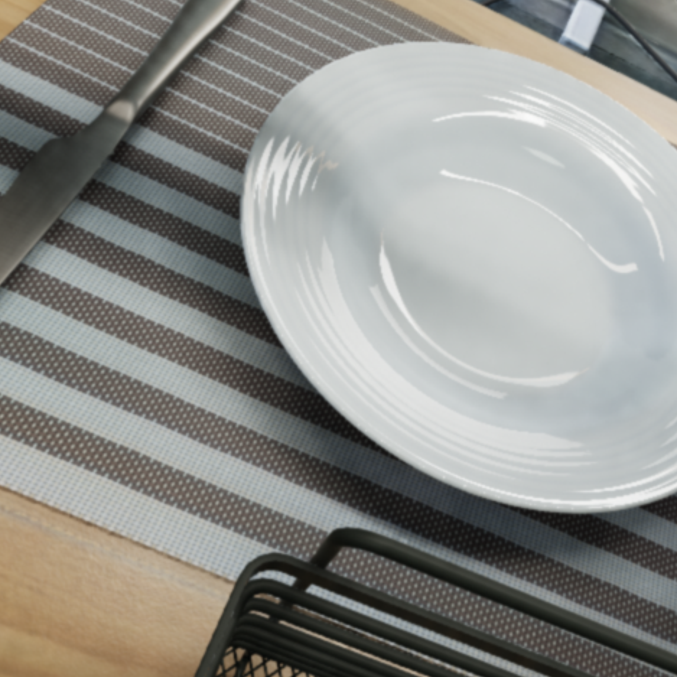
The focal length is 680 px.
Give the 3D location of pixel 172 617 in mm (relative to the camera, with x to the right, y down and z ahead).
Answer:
(-49, 83, 203)

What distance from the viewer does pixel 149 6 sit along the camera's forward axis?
330 mm

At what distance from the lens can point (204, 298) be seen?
0.848 ft

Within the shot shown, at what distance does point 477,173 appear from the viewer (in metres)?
0.303

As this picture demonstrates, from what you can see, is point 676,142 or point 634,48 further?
point 634,48

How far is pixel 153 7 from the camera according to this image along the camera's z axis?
330mm

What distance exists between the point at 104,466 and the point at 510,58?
239mm

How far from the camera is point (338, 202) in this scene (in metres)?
0.262

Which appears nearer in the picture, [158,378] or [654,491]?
[654,491]

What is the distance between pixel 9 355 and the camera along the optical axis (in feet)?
0.766

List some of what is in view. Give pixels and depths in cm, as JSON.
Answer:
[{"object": "white plate", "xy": [529, 298], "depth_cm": 27.9}, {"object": "silver knife", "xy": [22, 215], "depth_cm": 25.5}]

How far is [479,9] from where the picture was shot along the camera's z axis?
39.0 centimetres

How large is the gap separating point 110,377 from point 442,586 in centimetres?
13.1

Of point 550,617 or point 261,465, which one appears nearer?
point 550,617

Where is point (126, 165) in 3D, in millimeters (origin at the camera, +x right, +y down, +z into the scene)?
(-81, -66, 282)

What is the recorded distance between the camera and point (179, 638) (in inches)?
7.90

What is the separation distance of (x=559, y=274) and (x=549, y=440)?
0.093 meters

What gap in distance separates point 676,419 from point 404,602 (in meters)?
0.183
